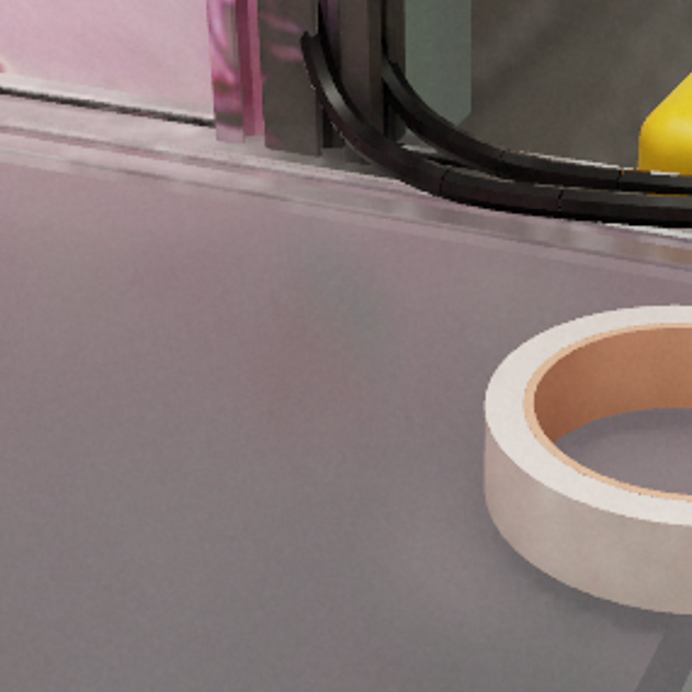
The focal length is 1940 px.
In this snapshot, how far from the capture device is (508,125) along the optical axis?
692 millimetres

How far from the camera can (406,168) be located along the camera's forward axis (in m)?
0.608

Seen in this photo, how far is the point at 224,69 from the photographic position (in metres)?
0.656

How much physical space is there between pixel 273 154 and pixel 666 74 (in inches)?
6.40

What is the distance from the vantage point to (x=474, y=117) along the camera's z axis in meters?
0.699

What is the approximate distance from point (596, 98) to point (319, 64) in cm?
12.4

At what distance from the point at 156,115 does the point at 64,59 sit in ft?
0.144

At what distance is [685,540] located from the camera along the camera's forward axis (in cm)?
42.2

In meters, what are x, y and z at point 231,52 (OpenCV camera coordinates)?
(-0.038, -0.099, 0.652)

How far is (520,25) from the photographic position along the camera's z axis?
0.776 m

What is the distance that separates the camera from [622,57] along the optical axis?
0.743m

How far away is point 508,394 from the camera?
0.469 m

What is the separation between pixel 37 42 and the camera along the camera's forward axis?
2.362ft

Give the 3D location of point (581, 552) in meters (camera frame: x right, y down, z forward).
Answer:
(0.053, 0.046, 0.435)

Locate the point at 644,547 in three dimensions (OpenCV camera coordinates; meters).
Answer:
(0.065, 0.044, 0.426)
